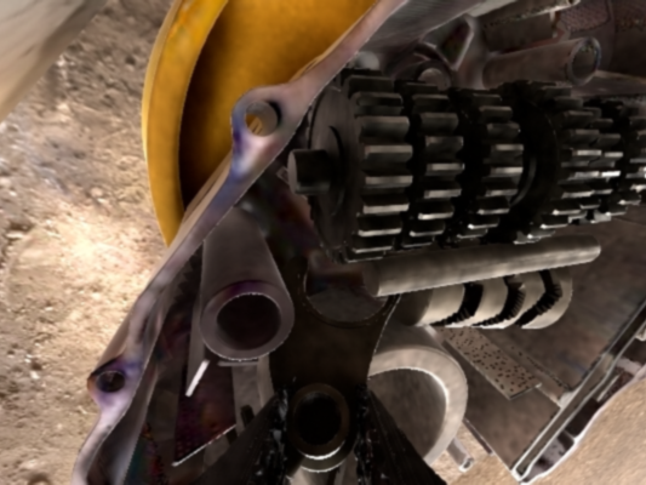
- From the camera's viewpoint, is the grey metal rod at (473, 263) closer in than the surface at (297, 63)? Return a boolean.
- True
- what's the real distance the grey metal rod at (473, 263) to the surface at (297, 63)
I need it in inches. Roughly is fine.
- 5 inches
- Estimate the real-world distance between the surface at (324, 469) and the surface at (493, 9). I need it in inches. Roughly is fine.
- 6 inches
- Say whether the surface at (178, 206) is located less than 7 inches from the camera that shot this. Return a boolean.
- True
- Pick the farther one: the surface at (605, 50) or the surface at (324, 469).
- The surface at (605, 50)
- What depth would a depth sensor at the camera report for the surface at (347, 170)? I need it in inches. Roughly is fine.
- 3 inches
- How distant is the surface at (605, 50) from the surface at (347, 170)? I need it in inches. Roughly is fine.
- 5 inches
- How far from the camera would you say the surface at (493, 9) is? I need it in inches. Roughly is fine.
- 4 inches
